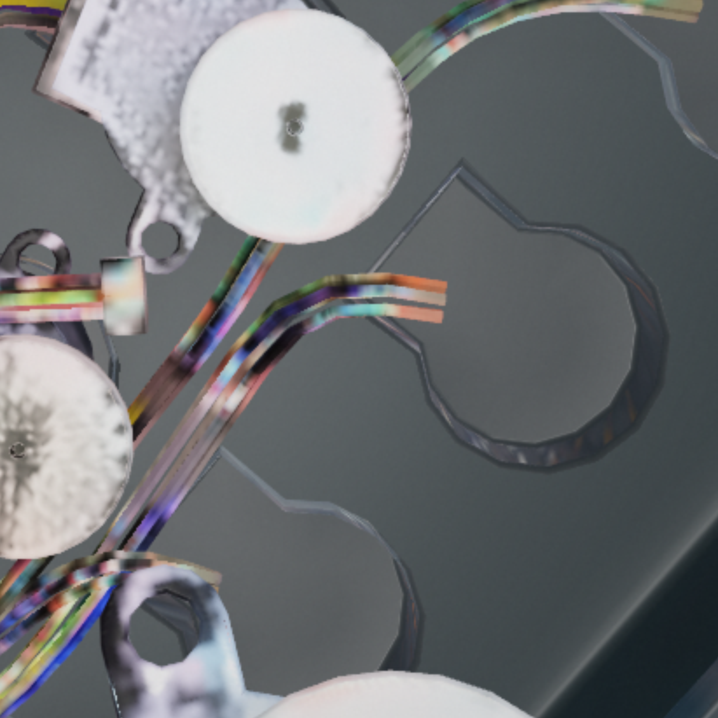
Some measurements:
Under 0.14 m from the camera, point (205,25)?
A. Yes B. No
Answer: B.
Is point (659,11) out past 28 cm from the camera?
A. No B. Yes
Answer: A.
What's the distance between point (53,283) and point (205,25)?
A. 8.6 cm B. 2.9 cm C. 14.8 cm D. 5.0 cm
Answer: B.
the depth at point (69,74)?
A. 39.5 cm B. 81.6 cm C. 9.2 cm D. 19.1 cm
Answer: D.
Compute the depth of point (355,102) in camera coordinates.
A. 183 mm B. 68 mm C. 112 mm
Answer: A.
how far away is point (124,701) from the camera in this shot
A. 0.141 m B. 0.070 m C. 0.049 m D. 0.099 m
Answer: D.
